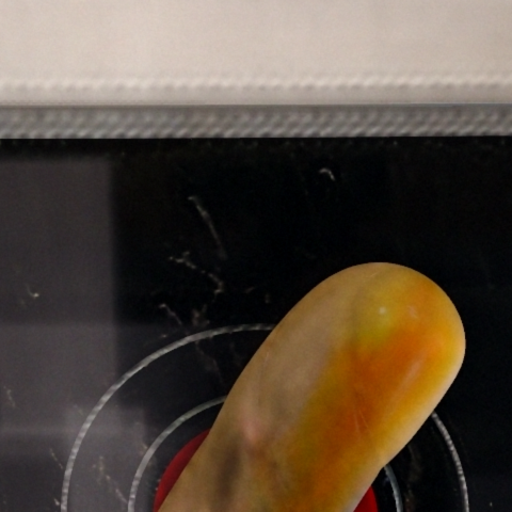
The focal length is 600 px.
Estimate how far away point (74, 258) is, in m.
0.127
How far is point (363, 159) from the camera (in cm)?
12.3
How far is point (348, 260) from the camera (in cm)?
12.6
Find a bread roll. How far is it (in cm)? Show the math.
Location: (299, 395)
Endpoints: (249, 361), (386, 464)
Span in pixels = √((386 − 249)² + (464 − 361)²) = 171 px
True span ≈ 3.1 cm
Distance from the camera = focal length × true span / span in pixels = 600 × 3.1 / 171 = 10.9 cm
